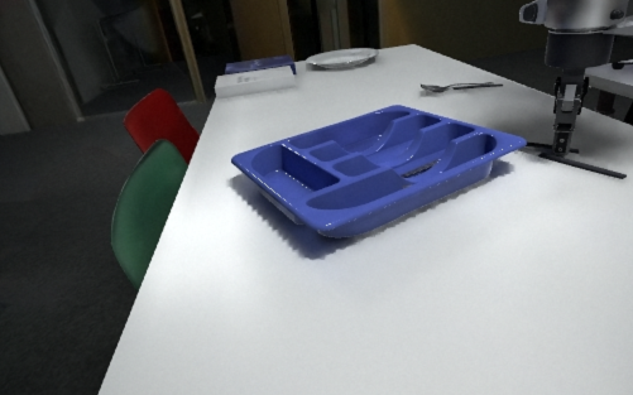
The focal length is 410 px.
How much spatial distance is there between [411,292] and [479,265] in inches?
3.14

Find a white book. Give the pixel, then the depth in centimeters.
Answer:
[241, 81], 120.9 centimeters

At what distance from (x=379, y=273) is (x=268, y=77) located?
926mm

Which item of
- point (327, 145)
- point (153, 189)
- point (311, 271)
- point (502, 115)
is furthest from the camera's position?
point (502, 115)

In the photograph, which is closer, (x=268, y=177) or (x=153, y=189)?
(x=268, y=177)

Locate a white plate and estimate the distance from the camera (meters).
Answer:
(363, 53), 1.483 meters

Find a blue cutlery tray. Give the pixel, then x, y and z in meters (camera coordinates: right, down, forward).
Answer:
[311, 165], at (-0.007, -0.045, 0.585)

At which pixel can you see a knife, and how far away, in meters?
(586, 167), 0.553 meters

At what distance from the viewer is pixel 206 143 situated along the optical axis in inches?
33.55

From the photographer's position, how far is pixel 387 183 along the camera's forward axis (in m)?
0.537

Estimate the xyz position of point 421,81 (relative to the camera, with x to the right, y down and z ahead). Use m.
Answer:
(0.279, -0.309, 1.082)

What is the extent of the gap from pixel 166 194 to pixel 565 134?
672 millimetres

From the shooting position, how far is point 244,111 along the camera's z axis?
103.4cm

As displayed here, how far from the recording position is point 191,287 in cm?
43.7

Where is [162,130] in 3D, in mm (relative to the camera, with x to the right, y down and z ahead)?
(-483, -210, 1271)

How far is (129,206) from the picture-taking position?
614 millimetres

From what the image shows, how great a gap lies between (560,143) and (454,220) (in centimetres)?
23.7

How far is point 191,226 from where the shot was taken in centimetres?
55.2

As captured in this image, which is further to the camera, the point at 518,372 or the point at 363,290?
the point at 363,290

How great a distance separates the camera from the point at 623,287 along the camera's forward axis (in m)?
0.363

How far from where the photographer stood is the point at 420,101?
92.5 cm
